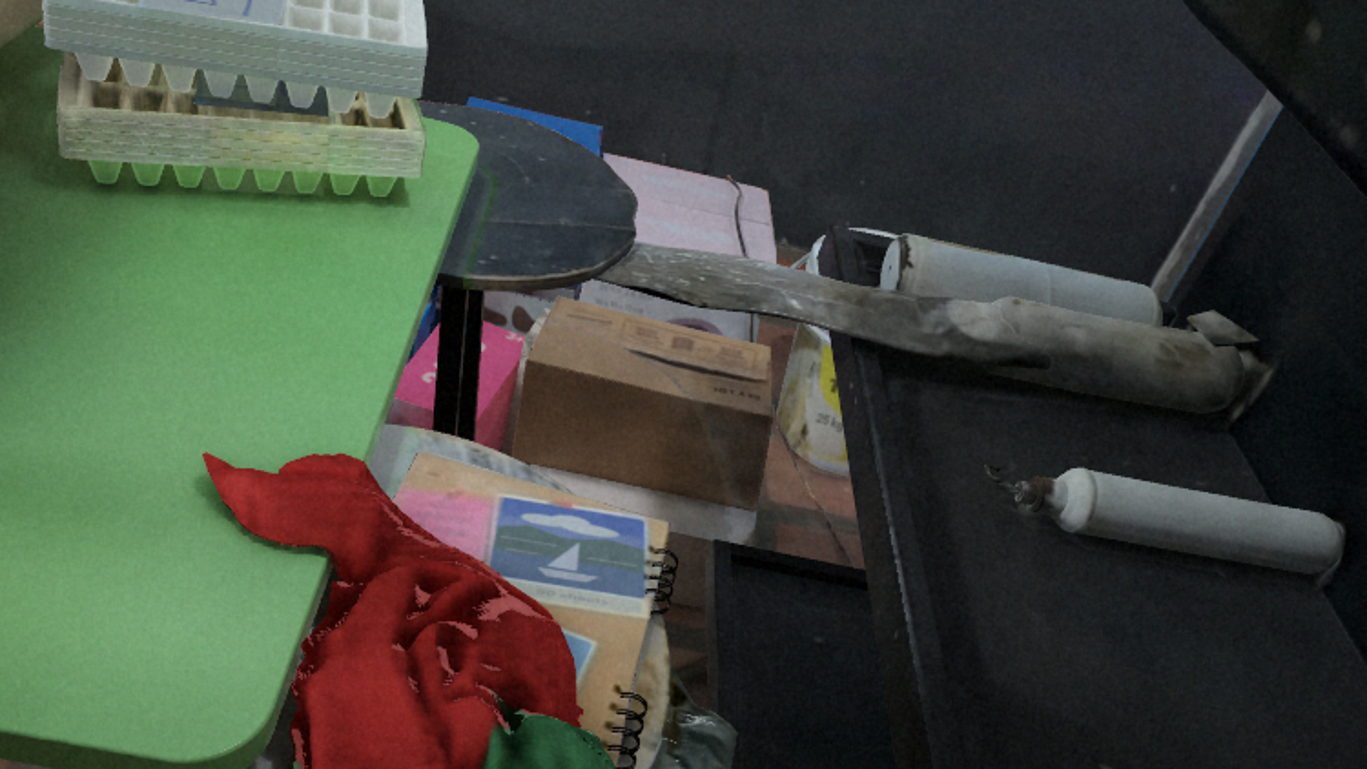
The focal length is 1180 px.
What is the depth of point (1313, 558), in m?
0.855
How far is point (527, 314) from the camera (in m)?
1.736
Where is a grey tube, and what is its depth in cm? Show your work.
Position in the image: (1094, 512)
Edges: (995, 486), (1342, 546)
Span in the image = sqrt((1342 - 995)^2 + (546 - 486)^2) = 352 px
Actual span: about 26.0 cm
Distance from the camera = focal length * actual span / span in the image = 1180 * 26.0 / 352 = 87.2 cm
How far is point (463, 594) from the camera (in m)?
0.585
